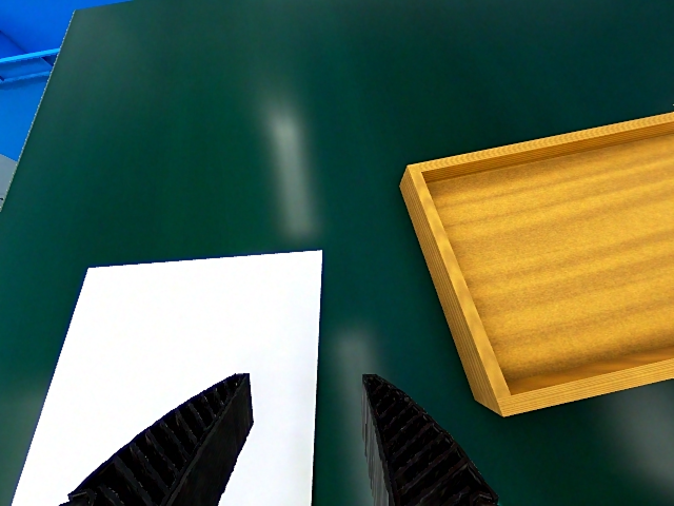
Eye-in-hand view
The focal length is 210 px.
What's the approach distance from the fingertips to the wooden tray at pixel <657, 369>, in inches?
0.7 in
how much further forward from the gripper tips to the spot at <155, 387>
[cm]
4.0 cm
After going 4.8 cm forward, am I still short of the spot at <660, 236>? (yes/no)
Yes
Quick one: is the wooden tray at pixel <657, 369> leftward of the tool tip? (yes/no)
No
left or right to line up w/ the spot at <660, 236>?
Right
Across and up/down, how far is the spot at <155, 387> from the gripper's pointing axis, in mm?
Left: 106 mm, down: 33 mm
